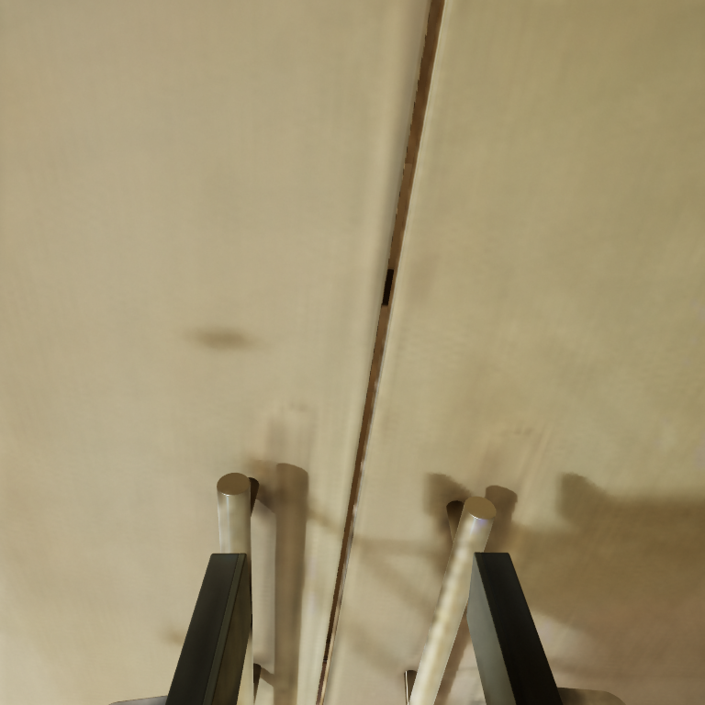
**does the camera sit more than 0.076 meters from the spot at pixel [160, 357]
(Y/N)**
Y

**In terms of distance to the camera, which is greater: the spot at pixel [164, 497] or the spot at pixel [467, 31]? Use a full sentence.**
Between the spot at pixel [164, 497] and the spot at pixel [467, 31], the greater distance from the camera belongs to the spot at pixel [164, 497].

**how much behind the spot at pixel [342, 115] is the spot at pixel [654, 644]
Answer in m. A rough figure will do. Use a full sentence.**
The camera's distance to the spot at pixel [654, 644] is greater than its distance to the spot at pixel [342, 115] by 0.12 meters.

